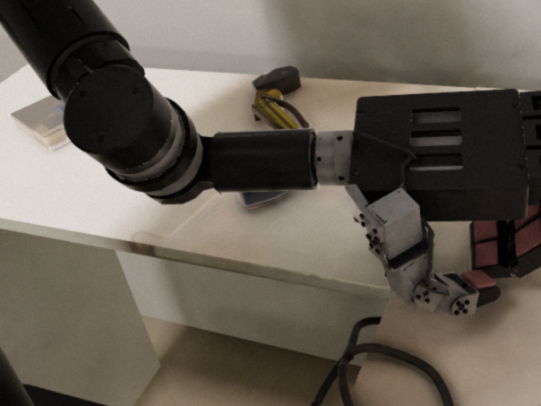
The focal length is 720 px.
[request] Is it the case that point 294,339 is closer to the camera than point 261,135?
[reply] no
[request] does point 170,59 exceed 300 centimetres in distance from the camera
[reply] no
[request] Depth order question: does point 54,247 come after point 184,116 going away from the camera?
[reply] yes
[request] What's the depth to point 141,56? In centimeters, please.
[reply] around 126 centimetres
[request] Let me know the depth of point 191,323. In centimeters, please.
[reply] around 171 centimetres
